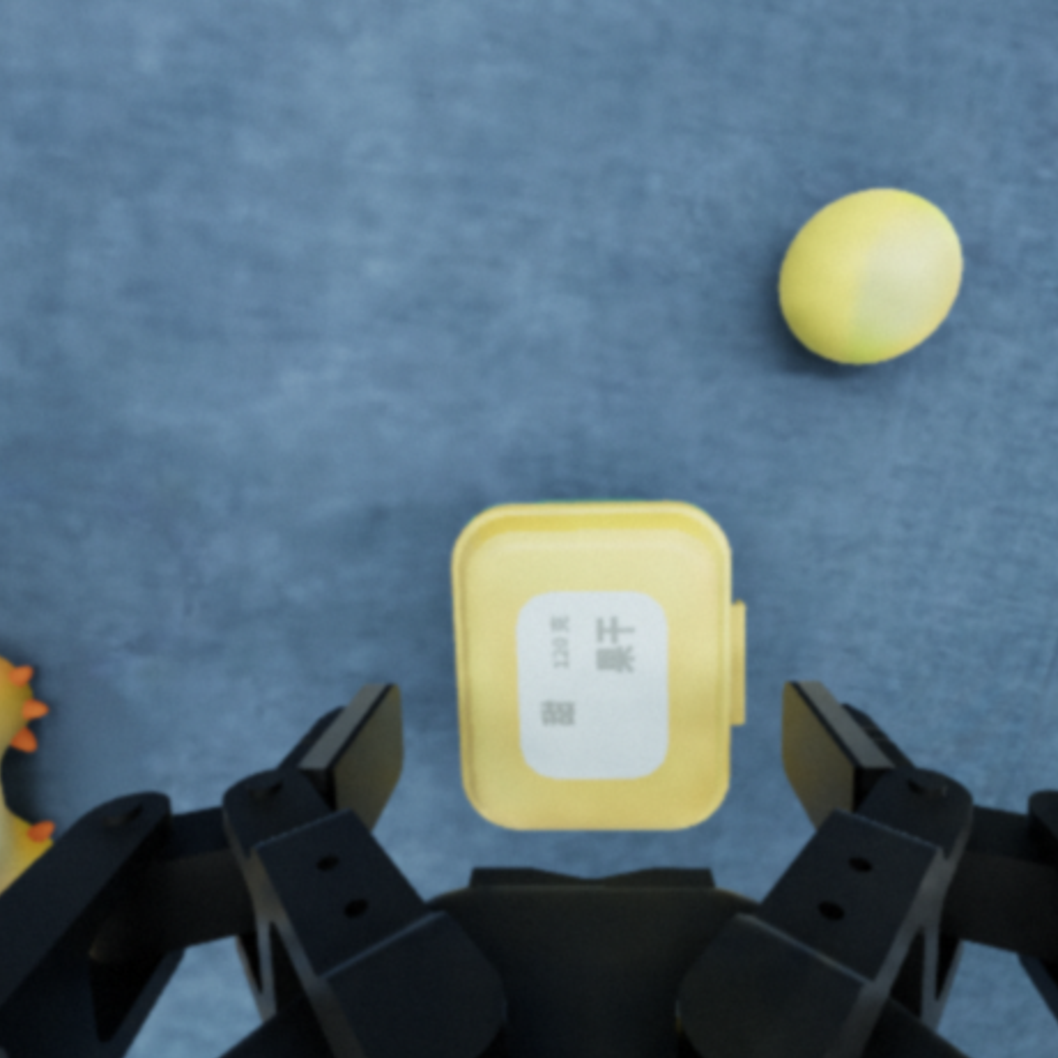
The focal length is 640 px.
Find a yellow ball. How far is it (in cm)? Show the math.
Pixel: (861, 247)
Opposite edges: (870, 191), (870, 362)
Size in pixels = 362 - 191 = 171 px
Actual size ≈ 4.7 cm
Depth = focal length × actual size / size in pixels = 640 × 4.7 / 171 = 17.6 cm
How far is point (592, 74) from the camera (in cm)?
21.2
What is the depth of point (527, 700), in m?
0.16
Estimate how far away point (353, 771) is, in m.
0.12
